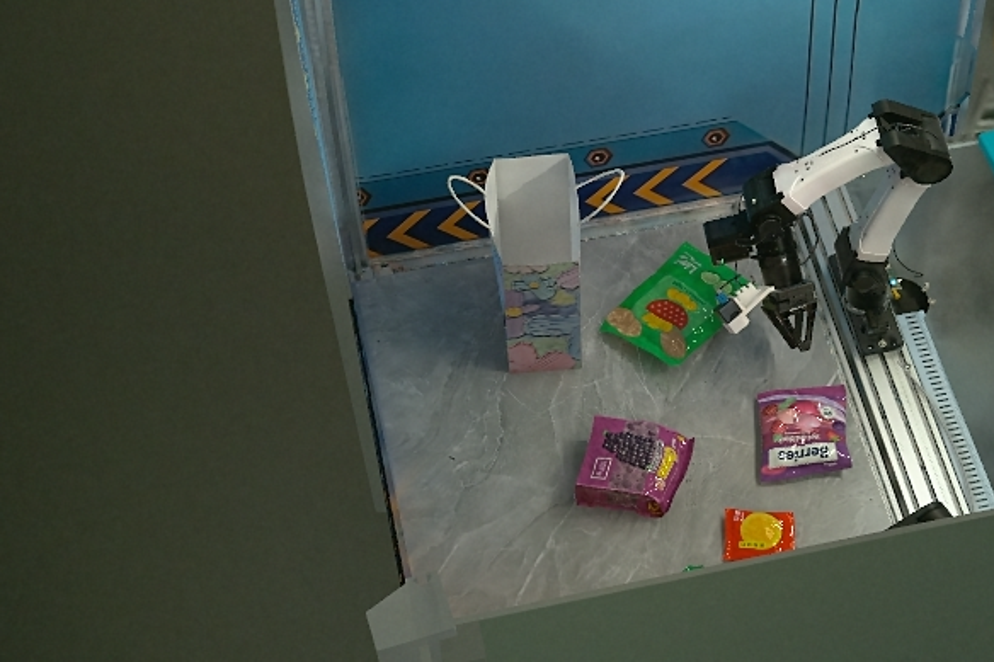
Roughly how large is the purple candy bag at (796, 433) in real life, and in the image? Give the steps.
Real span: about 12.8 cm
Endpoints: (761, 436), (845, 429)
Span in the image = sqrt((845 - 761)^2 + (436 - 429)^2) = 84 px
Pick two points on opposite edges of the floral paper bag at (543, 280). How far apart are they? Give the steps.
Real span: about 33.5 cm
Endpoints: (534, 156), (550, 370)
Span in the image = sqrt((550 - 534)^2 + (370 - 156)^2) = 215 px
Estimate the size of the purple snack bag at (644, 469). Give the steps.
Real span: about 14.8 cm
Endpoints: (585, 457), (683, 477)
Span in the image = sqrt((683 - 585)^2 + (477 - 457)^2) = 100 px
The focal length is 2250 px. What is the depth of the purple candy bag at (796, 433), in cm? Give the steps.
Distance = focal length * real span / span in the image = 2250 * 12.8 / 84 = 342.9 cm
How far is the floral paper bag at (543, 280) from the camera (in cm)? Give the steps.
Distance = focal length * real span / span in the image = 2250 * 33.5 / 215 = 350.6 cm
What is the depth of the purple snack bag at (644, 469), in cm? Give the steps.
Distance = focal length * real span / span in the image = 2250 * 14.8 / 100 = 333.0 cm
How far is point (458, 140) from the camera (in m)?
3.54
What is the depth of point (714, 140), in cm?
367.9
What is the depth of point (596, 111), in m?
3.56
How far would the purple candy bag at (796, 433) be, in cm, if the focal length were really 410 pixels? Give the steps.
Distance = focal length * real span / span in the image = 410 * 12.8 / 84 = 62.5 cm
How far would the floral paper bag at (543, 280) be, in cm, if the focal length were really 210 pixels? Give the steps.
Distance = focal length * real span / span in the image = 210 * 33.5 / 215 = 32.7 cm
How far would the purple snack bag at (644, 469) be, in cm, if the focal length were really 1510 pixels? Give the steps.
Distance = focal length * real span / span in the image = 1510 * 14.8 / 100 = 223.5 cm
